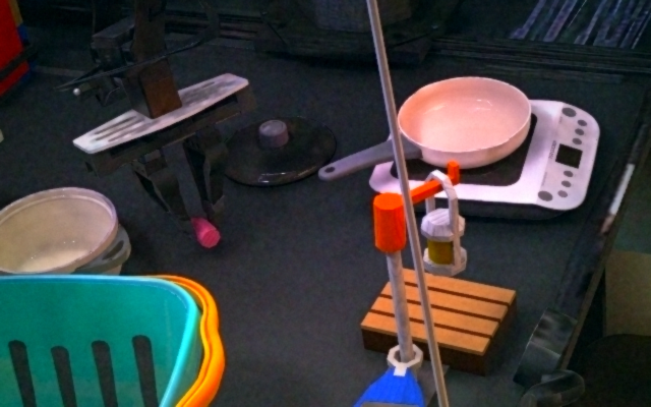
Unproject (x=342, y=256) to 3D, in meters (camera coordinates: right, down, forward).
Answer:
(0.014, 0.045, 1.164)

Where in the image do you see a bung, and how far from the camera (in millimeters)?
(209,236), 1165 millimeters

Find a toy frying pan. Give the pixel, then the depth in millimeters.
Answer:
[478, 123], 1232 millimeters

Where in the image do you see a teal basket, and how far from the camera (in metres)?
[175, 332], 0.971 metres

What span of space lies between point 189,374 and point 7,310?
0.579 feet

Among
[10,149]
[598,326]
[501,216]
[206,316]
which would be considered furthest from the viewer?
[598,326]

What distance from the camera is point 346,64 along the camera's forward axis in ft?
4.649

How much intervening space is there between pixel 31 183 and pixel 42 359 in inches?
13.44

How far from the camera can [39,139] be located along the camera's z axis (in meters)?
1.379

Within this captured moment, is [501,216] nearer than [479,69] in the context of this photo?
Yes

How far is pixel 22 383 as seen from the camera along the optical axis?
1091 millimetres

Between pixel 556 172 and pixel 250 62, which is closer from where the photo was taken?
pixel 556 172

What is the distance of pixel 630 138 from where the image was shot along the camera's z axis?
124.5cm

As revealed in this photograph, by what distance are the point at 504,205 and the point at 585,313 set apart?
0.116m

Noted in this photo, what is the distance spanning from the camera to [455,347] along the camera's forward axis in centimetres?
102.0

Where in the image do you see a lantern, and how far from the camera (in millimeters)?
(439,257), 976 millimeters

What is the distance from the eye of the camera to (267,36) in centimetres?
142.8

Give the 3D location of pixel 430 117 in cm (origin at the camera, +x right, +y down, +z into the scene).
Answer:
(9.6, -7.8, 124.4)

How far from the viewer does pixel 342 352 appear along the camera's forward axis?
1.069 meters

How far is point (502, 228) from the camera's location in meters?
1.165

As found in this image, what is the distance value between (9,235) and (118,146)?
14.9 cm
